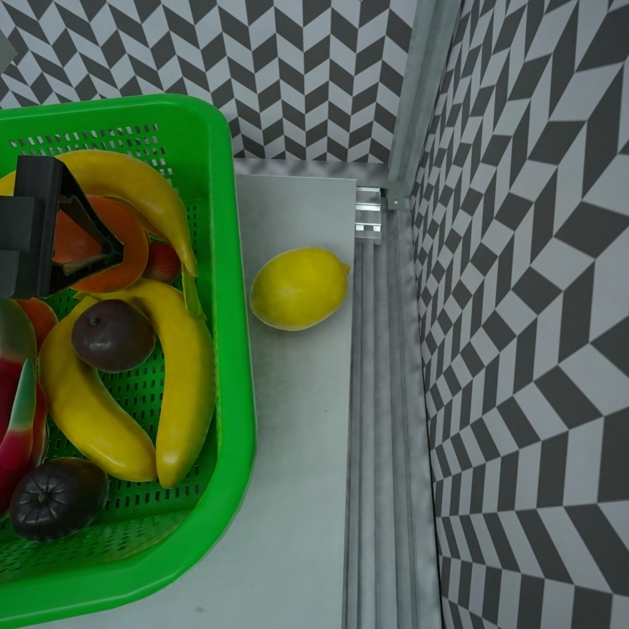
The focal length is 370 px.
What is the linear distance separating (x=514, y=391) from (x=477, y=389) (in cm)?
4.5

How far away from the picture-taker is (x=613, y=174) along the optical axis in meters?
0.12

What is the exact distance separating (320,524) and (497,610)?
0.11 m

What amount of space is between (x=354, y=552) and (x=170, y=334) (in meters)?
0.20

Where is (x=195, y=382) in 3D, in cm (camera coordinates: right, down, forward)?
(-8.2, 4.7, 25.4)

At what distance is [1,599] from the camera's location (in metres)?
0.15

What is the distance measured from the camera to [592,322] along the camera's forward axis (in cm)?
13.2

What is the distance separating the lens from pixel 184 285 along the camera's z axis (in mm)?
288

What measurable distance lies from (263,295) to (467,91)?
0.21m

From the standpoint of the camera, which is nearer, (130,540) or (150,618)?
(130,540)

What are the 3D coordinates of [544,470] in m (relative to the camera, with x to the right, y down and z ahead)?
(0.097, 0.066, 0.155)

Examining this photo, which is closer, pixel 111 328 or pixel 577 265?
pixel 577 265

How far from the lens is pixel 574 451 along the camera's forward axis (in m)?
0.14

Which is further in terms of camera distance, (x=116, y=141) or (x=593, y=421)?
(x=116, y=141)

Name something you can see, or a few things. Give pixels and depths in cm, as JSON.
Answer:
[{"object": "yellow fake fruit", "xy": [308, 289], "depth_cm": 27.6}, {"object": "dark purple round fruit", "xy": [110, 341], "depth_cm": 25.4}]

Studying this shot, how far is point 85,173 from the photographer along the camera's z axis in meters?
0.28

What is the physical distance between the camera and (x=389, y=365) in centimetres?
34.0

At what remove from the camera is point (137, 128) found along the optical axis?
435 millimetres
